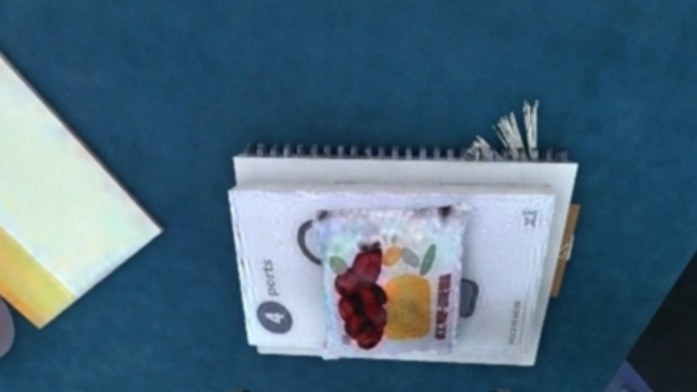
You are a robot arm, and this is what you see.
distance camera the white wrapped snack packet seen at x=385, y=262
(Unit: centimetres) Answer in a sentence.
The distance between the lens and the white wrapped snack packet seen at x=385, y=262 is 22.5 centimetres.
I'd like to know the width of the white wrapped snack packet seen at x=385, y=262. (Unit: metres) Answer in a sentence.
To fit around the white wrapped snack packet seen at x=385, y=262, the fingers should spread 0.079 metres.
